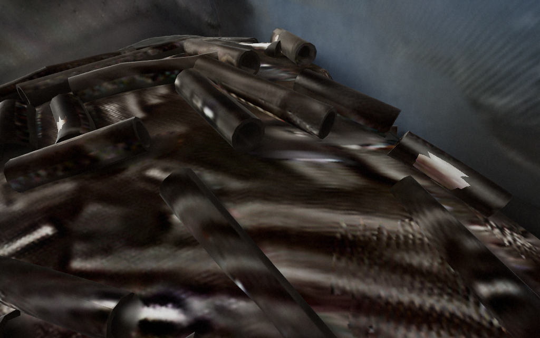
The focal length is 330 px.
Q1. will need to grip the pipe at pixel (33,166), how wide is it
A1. Around 15 mm.

